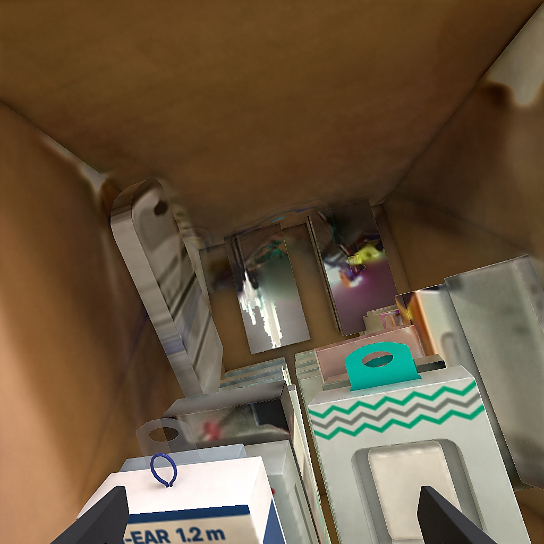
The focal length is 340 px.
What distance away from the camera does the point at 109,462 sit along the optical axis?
0.193 m

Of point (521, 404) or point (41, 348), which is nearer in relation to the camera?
point (41, 348)

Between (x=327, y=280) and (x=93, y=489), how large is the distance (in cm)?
36.4

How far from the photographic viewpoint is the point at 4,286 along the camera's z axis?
0.510 feet

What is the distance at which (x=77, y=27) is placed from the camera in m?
0.154

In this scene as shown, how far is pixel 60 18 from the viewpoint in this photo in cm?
14.8

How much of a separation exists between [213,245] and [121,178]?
260 millimetres

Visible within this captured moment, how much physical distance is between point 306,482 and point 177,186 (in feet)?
0.885

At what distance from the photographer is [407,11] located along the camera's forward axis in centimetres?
18.6

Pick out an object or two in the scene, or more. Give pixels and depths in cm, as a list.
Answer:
- long grey white slab (178, 326): 24.8 cm

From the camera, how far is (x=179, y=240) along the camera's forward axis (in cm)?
30.5

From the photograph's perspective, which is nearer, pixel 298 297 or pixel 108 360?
pixel 108 360

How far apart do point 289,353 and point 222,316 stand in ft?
0.386

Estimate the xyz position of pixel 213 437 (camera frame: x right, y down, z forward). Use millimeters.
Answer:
(-41, 116, 238)

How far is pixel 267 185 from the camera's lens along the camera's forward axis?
36.9cm

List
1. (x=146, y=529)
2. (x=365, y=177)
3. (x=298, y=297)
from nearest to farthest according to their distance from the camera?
(x=146, y=529) < (x=365, y=177) < (x=298, y=297)

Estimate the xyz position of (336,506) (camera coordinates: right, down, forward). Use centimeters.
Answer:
(3.6, 13.1, 19.0)

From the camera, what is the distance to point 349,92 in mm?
243
